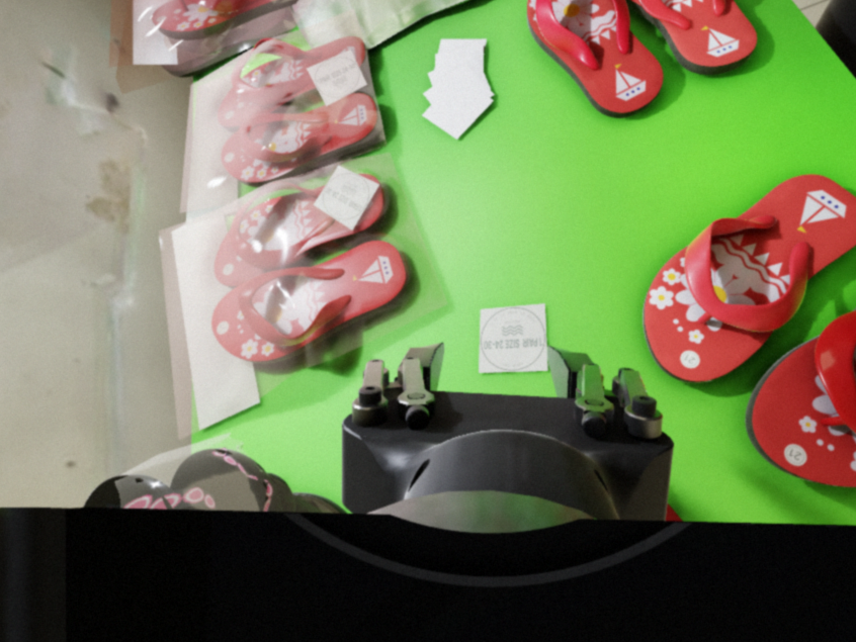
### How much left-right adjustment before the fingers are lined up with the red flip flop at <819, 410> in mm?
Looks like 181 millimeters right.

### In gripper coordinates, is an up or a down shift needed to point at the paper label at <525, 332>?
For pointing at the paper label at <525, 332>, the required vertical shift in the tool frame is down.

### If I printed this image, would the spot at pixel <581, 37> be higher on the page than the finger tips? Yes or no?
Yes.

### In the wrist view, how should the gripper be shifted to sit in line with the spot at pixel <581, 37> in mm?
75 millimeters right and 225 millimeters up, then it's aligned.

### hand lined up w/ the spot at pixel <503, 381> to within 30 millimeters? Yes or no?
No

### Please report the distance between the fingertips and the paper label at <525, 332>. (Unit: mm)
The fingertips are 85 millimeters from the paper label at <525, 332>.

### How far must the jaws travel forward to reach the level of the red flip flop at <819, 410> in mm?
Around 9 millimeters forward.

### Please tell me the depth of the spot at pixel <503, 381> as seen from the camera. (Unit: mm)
The spot at pixel <503, 381> sits about 314 millimeters away.

